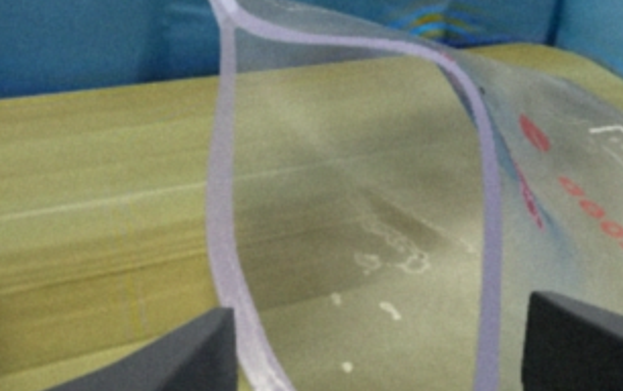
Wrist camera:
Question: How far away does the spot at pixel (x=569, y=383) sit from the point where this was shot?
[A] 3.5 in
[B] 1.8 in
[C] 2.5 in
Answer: [A]

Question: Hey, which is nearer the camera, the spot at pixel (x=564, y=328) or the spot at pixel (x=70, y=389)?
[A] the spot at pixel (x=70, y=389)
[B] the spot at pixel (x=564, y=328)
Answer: [A]

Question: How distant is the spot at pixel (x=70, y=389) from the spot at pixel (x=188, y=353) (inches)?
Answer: 0.6 in.

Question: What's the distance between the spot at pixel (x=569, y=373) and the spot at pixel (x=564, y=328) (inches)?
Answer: 0.2 in.

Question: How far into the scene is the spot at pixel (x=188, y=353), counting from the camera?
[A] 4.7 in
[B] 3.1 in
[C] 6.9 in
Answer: [B]

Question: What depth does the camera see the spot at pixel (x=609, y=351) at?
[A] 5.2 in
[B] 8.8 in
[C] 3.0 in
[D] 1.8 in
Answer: [C]

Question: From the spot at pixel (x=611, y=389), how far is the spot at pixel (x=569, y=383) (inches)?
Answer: 0.5 in.

